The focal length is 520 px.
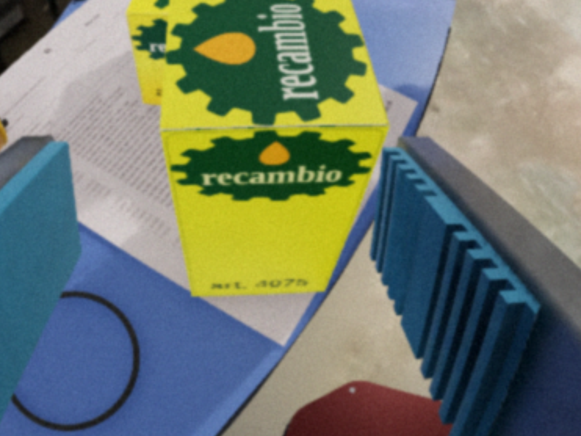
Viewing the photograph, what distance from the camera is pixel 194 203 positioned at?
0.623ft

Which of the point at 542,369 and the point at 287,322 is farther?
the point at 287,322

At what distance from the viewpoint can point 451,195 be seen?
0.064 metres

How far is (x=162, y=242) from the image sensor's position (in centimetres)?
28.8

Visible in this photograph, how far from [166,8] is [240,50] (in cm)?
13.0

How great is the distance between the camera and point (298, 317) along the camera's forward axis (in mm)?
274

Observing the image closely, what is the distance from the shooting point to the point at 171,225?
294mm

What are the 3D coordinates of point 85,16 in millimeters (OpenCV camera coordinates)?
(-168, -168, 383)

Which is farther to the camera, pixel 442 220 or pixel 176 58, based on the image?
pixel 176 58

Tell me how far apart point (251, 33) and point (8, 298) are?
145 millimetres

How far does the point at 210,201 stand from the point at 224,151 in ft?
0.102

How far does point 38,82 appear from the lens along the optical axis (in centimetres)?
34.3

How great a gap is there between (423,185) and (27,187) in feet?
0.172

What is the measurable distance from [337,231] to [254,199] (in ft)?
0.150

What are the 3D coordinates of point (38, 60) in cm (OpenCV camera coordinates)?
(-19.4, -12.2, 35.4)

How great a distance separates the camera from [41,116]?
32.6 centimetres

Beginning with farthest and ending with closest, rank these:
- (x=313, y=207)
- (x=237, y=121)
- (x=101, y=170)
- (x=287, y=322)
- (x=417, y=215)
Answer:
1. (x=101, y=170)
2. (x=287, y=322)
3. (x=313, y=207)
4. (x=237, y=121)
5. (x=417, y=215)

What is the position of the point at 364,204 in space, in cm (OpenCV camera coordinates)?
(4.5, -0.8, 31.3)

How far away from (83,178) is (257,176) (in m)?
0.172

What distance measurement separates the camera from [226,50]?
0.560 ft

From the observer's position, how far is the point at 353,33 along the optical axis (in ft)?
0.594

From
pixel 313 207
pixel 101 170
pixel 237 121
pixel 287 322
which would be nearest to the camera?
pixel 237 121

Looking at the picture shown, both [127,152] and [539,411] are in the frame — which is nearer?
[539,411]
